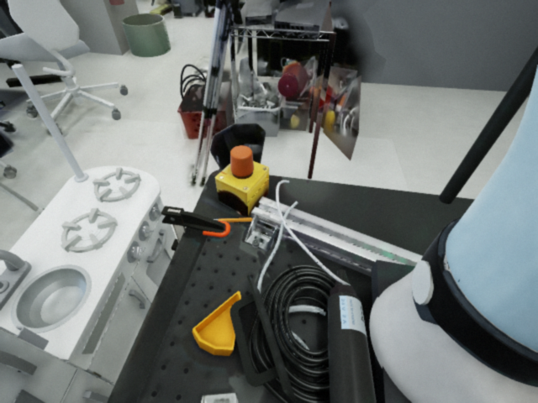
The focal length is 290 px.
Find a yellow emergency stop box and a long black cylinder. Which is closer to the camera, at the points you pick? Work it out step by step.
Yellow emergency stop box: at (233, 192), depth ≈ 47.3 cm
Long black cylinder: at (345, 385), depth ≈ 25.4 cm
Comparison: 25.4 < 47.3
Closer to the camera: long black cylinder
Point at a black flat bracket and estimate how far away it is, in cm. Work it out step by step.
Location: (247, 363)
Opposite edges: (238, 349), (274, 337)
Size in pixels = sqrt((274 - 238)^2 + (349 - 337)^2) = 38 px
Real size ≈ 4.4 cm
Depth = focal length * real size / size in pixels = 290 * 4.4 / 38 = 33.6 cm
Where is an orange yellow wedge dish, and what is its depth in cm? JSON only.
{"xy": [222, 332], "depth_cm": 34.9}
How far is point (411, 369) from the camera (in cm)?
25.0
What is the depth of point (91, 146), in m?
1.770
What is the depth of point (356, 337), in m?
0.286
